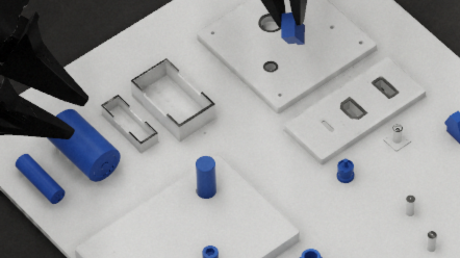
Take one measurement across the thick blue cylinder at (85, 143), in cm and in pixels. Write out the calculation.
Actual span: about 3.3 cm
Edge pixels: (69, 160), (97, 131)
Apparent span = sqrt((97 - 69)^2 + (160 - 131)^2) = 40 px
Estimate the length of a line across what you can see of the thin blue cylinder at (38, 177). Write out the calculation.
Actual span: about 5.1 cm
Edge pixels: (18, 157), (61, 200)
Apparent span = sqrt((61 - 18)^2 + (200 - 157)^2) = 61 px
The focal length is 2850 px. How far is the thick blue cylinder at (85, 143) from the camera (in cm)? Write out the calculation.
Depth = focal length * actual span / apparent span = 2850 * 3.3 / 40 = 235.1 cm
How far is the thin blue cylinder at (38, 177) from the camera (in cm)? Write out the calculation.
Depth = focal length * actual span / apparent span = 2850 * 5.1 / 61 = 238.3 cm
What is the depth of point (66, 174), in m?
2.37
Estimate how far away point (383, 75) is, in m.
2.43
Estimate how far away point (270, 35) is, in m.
2.45
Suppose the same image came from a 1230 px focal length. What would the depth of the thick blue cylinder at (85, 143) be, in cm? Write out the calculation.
Depth = focal length * actual span / apparent span = 1230 * 3.3 / 40 = 101.5 cm
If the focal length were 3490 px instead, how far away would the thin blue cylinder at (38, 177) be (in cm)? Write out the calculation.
Depth = focal length * actual span / apparent span = 3490 * 5.1 / 61 = 291.8 cm
